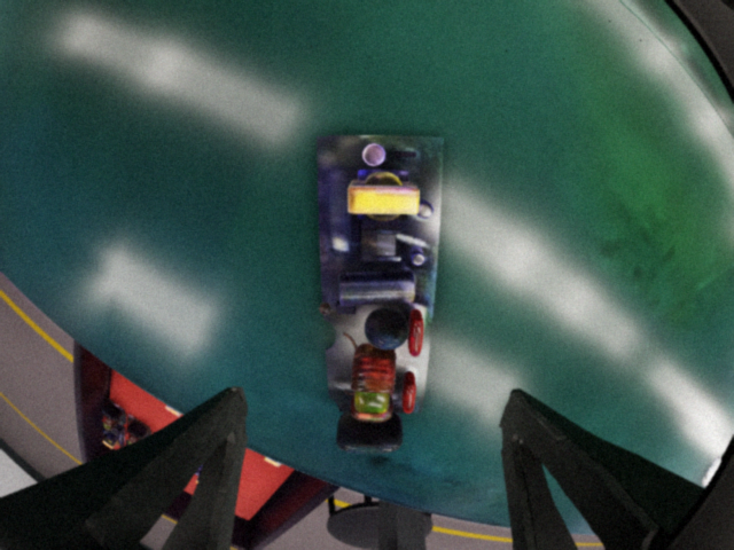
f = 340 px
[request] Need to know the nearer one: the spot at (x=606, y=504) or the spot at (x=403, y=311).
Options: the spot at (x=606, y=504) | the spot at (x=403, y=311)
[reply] the spot at (x=606, y=504)
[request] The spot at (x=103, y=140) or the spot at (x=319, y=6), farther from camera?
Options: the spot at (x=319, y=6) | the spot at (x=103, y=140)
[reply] the spot at (x=103, y=140)
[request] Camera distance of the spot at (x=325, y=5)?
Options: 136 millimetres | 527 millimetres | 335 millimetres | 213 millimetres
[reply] 136 millimetres
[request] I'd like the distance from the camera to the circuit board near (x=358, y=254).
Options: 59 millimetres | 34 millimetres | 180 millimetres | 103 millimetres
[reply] 180 millimetres
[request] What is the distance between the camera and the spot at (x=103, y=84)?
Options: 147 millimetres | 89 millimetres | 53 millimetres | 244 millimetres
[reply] 147 millimetres
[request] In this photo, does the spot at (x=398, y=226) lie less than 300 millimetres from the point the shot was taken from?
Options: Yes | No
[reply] Yes
